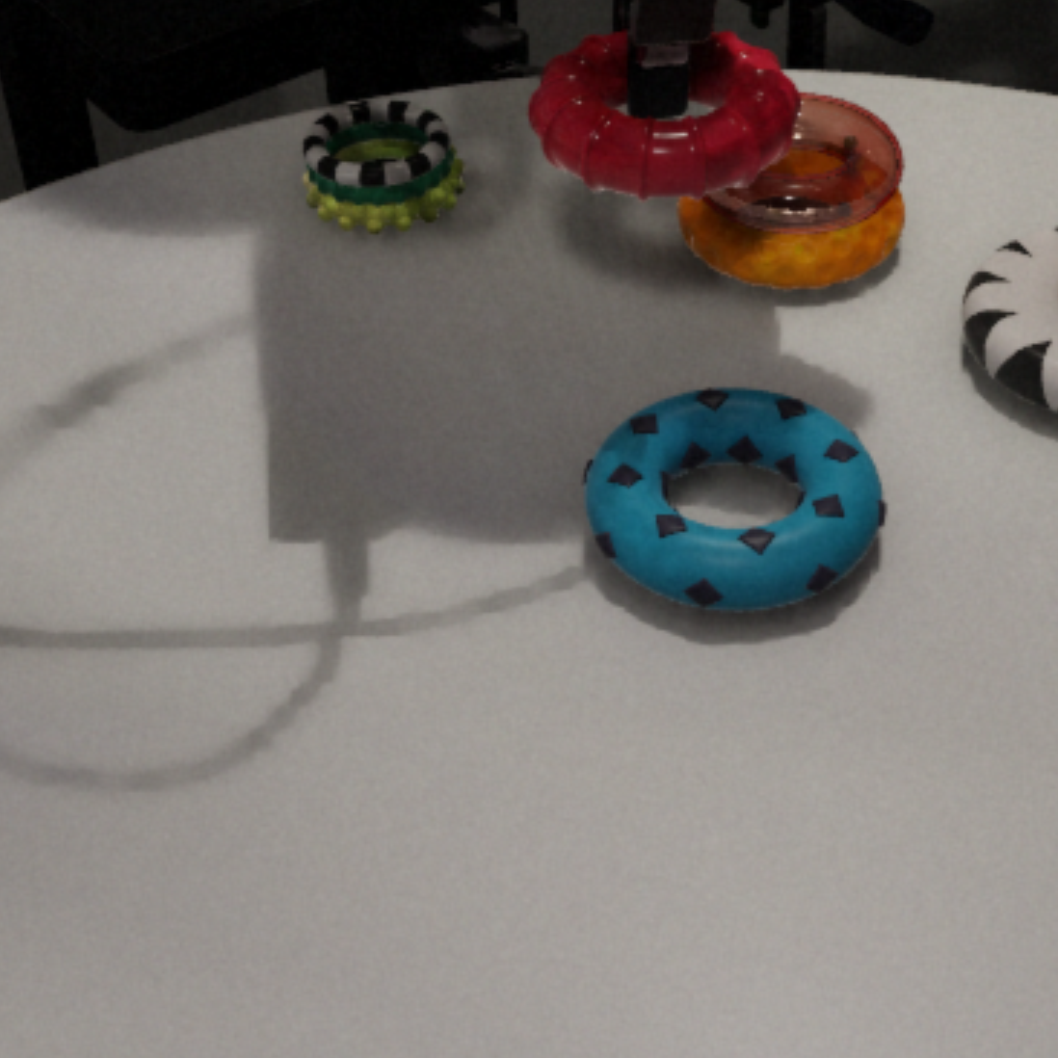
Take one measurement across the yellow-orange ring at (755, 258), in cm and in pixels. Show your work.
Actual span ≈ 8.1 cm
Edges: (688, 245), (901, 236)
Apparent span = √((901 − 688)² + (245 − 236)²) = 213 px
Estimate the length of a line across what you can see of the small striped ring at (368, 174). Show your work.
Actual span ≈ 6.0 cm
Edges: (303, 144), (450, 144)
Apparent span = 450 − 303 = 147 px
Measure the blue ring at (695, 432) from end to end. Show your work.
Actual span ≈ 9.4 cm
Edges: (584, 498), (880, 498)
Apparent span = 880 − 584 = 296 px
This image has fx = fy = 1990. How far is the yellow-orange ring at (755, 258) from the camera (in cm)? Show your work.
Distance = focal length × actual span / apparent span = 1990 × 8.1 / 213 = 75.7 cm
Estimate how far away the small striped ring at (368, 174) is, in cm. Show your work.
Distance = focal length × actual span / apparent span = 1990 × 6.0 / 147 = 81.2 cm
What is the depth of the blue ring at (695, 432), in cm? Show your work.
Distance = focal length × actual span / apparent span = 1990 × 9.4 / 296 = 63.2 cm
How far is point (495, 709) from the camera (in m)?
0.600
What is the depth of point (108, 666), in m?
0.621
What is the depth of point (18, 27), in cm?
101.2
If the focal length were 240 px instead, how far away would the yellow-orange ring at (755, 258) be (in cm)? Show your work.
Distance = focal length × actual span / apparent span = 240 × 8.1 / 213 = 9.1 cm
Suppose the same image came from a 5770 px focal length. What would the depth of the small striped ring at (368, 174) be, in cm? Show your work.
Distance = focal length × actual span / apparent span = 5770 × 6.0 / 147 = 235.5 cm
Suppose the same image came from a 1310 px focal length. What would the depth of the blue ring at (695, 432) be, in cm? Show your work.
Distance = focal length × actual span / apparent span = 1310 × 9.4 / 296 = 41.6 cm
